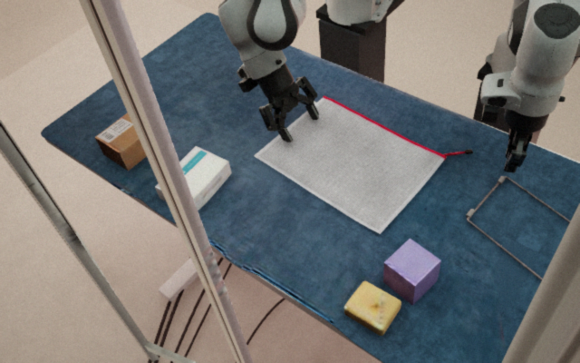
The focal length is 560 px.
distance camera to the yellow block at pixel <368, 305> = 0.991 m
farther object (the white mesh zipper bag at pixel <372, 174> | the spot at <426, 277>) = The white mesh zipper bag at pixel <372, 174>
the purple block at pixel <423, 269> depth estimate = 0.979 m
